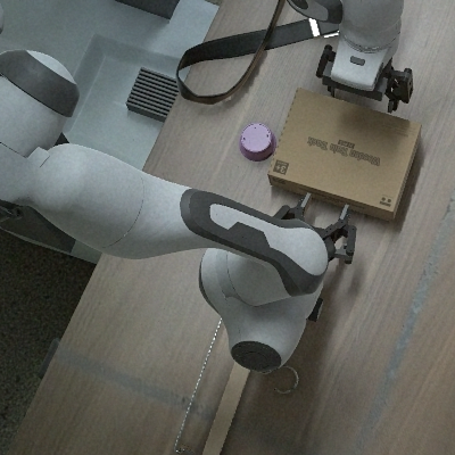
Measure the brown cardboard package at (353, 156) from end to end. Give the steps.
Real size ≈ 20.2 cm
Endpoints: (281, 134), (408, 173)
Apparent size = √((408 - 281)² + (173 - 134)²) = 133 px
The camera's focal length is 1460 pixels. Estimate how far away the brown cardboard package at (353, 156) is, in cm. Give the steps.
Distance = focal length × real size / apparent size = 1460 × 20.2 / 133 = 221.7 cm
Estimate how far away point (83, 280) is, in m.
3.11
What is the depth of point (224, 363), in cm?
220.0
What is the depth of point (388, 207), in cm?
219.4
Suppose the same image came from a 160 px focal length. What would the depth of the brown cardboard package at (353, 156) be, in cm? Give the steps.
Distance = focal length × real size / apparent size = 160 × 20.2 / 133 = 24.3 cm
